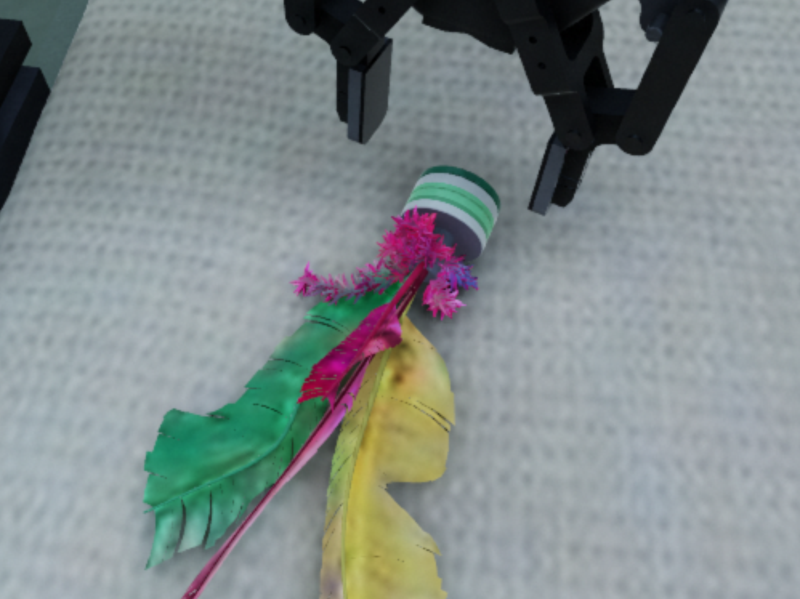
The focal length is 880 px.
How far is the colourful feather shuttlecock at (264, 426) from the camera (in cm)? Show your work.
Real size ≈ 10.8 cm
Edge pixels: (166, 413), (446, 452)
Size in pixels = √((446 - 166)² + (452 - 413)²) = 283 px
Depth = focal length × real size / size in pixels = 880 × 10.8 / 283 = 33.6 cm
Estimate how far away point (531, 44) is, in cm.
25.8
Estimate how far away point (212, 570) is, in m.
0.266
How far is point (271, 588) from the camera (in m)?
0.304
